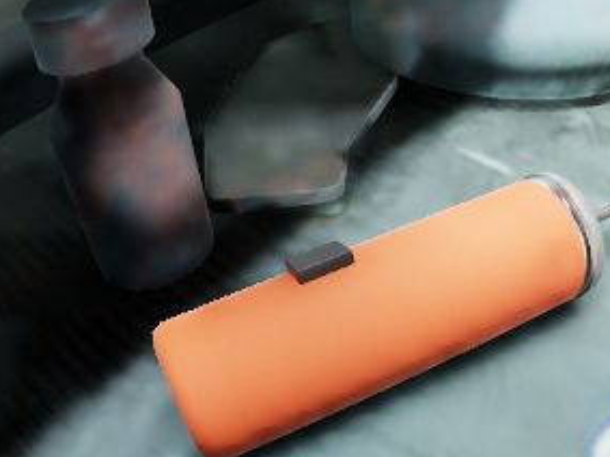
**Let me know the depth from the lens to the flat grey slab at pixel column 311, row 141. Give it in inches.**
10.6in

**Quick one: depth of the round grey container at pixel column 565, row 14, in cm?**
25.1cm

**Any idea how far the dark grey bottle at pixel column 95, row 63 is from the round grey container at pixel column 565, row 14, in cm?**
17.7cm

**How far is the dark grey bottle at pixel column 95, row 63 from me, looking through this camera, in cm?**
17.6cm

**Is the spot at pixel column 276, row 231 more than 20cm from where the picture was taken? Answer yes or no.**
Yes

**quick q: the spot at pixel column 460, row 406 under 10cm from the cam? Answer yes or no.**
No

